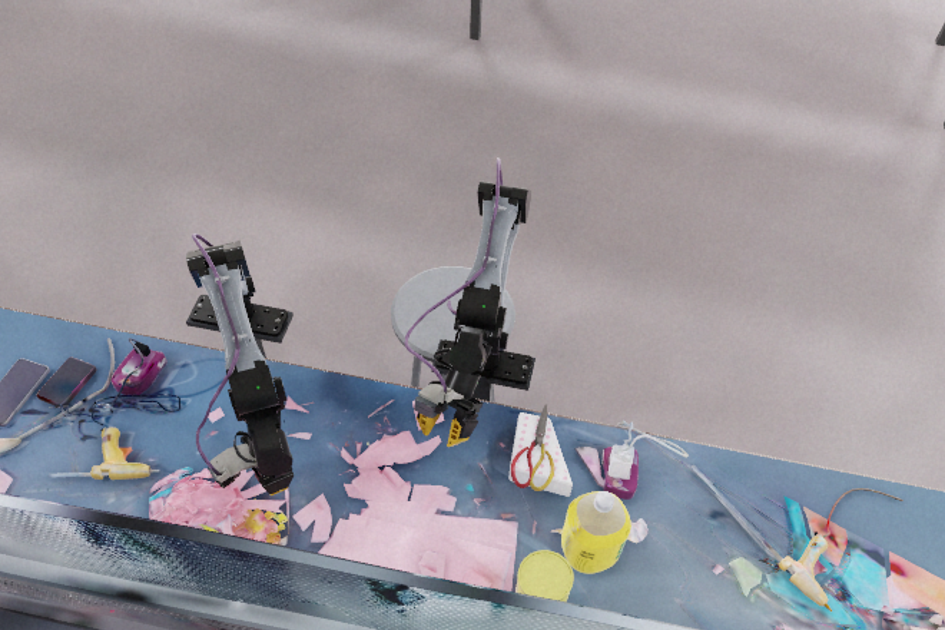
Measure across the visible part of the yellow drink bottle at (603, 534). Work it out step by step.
Physical size ~ 11.4 cm
Edge pixels: (564, 524), (626, 540)
Size in the image = sqrt((626 - 564)**2 + (540 - 524)**2) = 64 px
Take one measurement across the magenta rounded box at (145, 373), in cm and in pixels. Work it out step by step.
Physical size ~ 10.5 cm
Edge pixels: (130, 394), (161, 352)
Size in the image = sqrt((161 - 130)**2 + (394 - 352)**2) = 52 px
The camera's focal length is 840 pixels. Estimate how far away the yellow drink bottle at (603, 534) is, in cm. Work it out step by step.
Depth = focal length * physical size / size in the image = 840 * 11.4 / 64 = 149.6 cm
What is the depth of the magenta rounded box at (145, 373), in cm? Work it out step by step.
Depth = focal length * physical size / size in the image = 840 * 10.5 / 52 = 169.6 cm
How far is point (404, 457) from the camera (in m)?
1.649
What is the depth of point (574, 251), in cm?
301.8
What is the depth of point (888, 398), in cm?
273.1
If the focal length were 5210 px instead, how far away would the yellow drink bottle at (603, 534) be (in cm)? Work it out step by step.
Depth = focal length * physical size / size in the image = 5210 * 11.4 / 64 = 928.0 cm
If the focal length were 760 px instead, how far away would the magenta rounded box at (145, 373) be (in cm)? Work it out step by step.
Depth = focal length * physical size / size in the image = 760 * 10.5 / 52 = 153.5 cm
